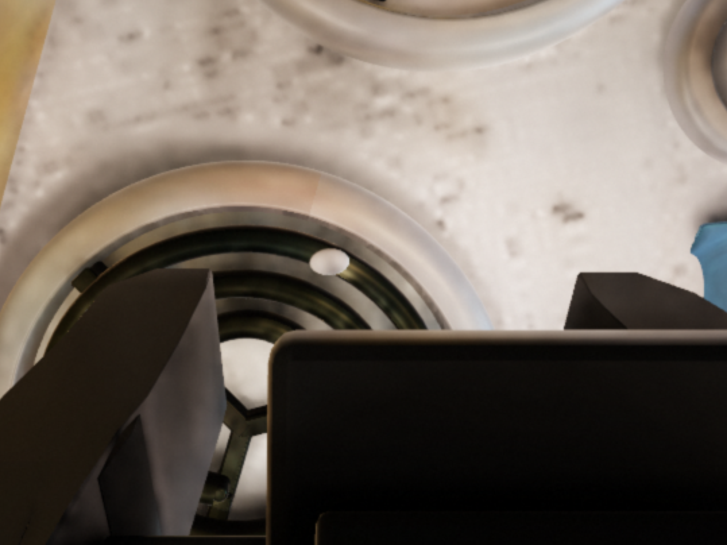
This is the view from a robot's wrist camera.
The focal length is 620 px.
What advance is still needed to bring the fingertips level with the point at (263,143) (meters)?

About 0.077 m.

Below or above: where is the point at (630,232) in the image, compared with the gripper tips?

In the image, the point at (630,232) is above the gripper tips.

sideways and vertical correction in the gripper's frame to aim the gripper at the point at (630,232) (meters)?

The gripper should go 0.071 m right and 0.023 m down.

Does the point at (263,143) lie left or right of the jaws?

I'm going with left.

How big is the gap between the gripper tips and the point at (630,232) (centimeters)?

roughly 10.2 cm

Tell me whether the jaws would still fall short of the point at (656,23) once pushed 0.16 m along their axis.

No

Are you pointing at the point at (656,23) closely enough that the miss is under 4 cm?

No

